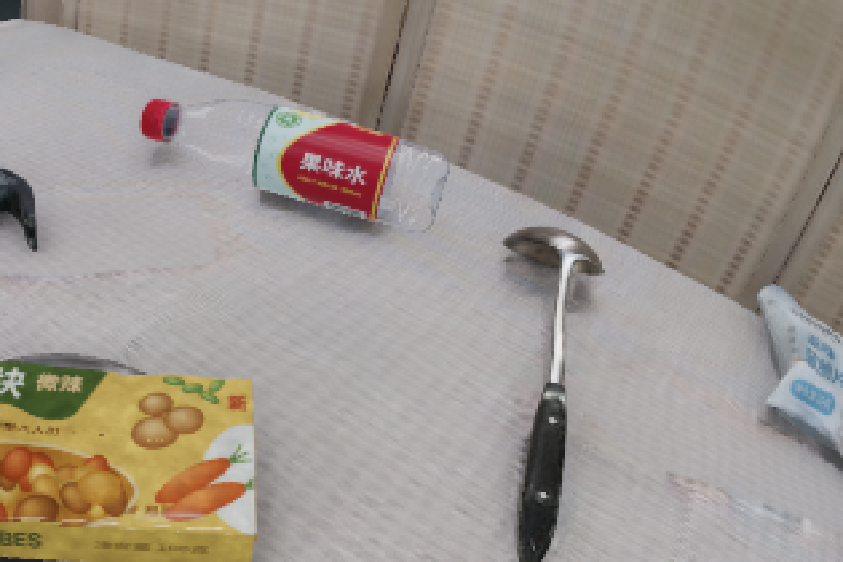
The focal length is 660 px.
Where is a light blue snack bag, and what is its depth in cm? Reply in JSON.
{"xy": [833, 378], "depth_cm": 39.3}
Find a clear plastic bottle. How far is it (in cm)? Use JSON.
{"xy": [228, 145], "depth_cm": 43.5}
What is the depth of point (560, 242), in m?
0.401
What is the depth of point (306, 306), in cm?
36.9
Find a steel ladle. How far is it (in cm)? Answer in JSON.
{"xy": [541, 480], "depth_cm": 27.9}
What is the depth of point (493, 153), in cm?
69.1
